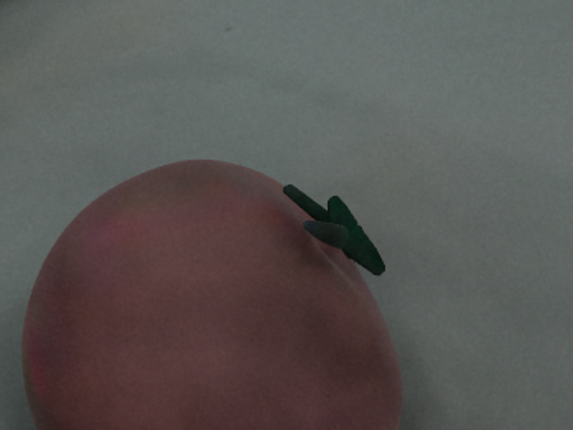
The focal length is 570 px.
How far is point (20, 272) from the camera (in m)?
0.139
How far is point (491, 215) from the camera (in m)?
0.151
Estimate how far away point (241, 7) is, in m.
0.218
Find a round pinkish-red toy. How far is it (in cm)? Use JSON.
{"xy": [280, 359], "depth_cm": 6.9}
